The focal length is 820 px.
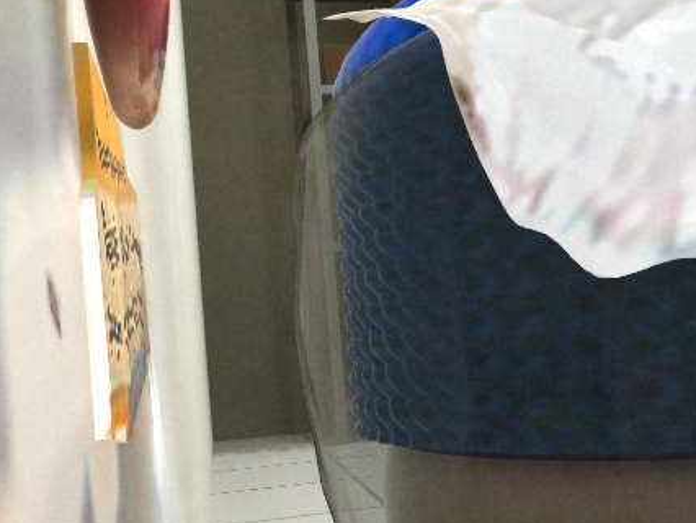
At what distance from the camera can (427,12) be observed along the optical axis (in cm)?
16.3

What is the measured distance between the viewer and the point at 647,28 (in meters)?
0.158

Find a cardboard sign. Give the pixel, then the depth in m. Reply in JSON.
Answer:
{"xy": [116, 275], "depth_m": 0.231}

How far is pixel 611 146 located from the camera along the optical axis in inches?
5.68

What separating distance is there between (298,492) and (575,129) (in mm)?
1375

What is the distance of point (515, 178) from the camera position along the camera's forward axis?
0.140m

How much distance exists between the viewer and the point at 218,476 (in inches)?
68.10

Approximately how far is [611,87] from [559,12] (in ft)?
0.074

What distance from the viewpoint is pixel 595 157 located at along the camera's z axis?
14.4cm

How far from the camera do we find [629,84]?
0.149 metres

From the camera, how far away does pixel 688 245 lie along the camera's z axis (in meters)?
0.136

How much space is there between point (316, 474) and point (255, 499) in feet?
0.794

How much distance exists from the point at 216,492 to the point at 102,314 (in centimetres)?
140.2

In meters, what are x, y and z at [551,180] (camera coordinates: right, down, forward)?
(0.035, -0.014, 0.140)

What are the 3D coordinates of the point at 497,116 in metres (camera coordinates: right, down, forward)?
(0.026, -0.025, 0.145)
